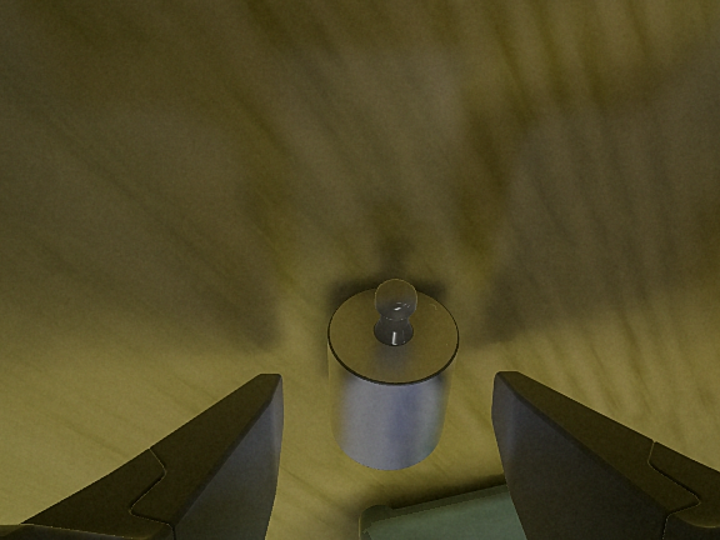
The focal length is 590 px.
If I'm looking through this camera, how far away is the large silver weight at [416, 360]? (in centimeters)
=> 9.8
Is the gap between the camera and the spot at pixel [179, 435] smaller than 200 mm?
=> Yes.
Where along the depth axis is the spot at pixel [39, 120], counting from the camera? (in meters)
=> 0.088
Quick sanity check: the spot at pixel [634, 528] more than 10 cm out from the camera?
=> No.
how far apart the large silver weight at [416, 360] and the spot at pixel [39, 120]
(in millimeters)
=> 68
